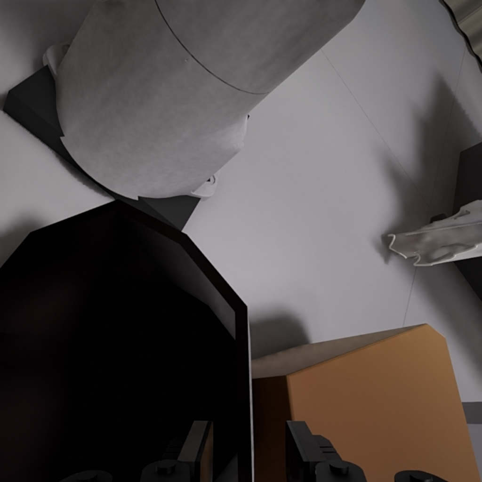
[request] Tool tip moves 30 centimetres along its heading. Still short of the spot at pixel 26,97 afterwards?
[reply] no
[request] Would the gripper still be short of the spot at pixel 206,418 after advancing 4.1 centimetres in the direction it points?
[reply] yes
[request] Where's the spot at pixel 206,418 relative to the claw, left or right?
[reply] left
[request] To have my jaws aim straight at the spot at pixel 211,257, which way in my camera view: up or down?
[reply] up
[request] left or right of the jaws: the spot at pixel 26,97
[reply] left
